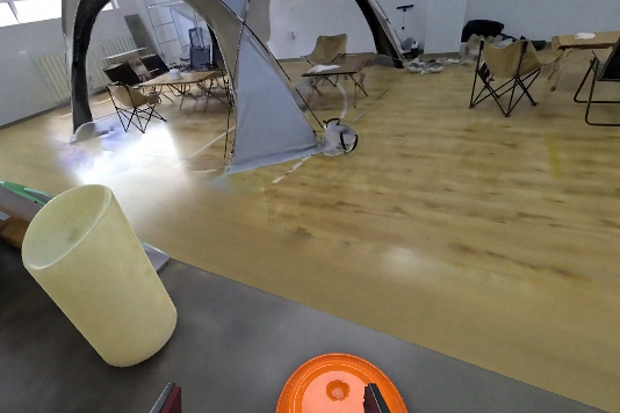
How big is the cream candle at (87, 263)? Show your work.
Physical size ≈ 15.6 cm
Edges: (52, 199), (141, 361)
Size in the image = sqrt((141 - 52)^2 + (361 - 199)^2) = 185 px
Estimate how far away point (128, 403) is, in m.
0.249
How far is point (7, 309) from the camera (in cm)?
35.9
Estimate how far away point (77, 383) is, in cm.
27.0
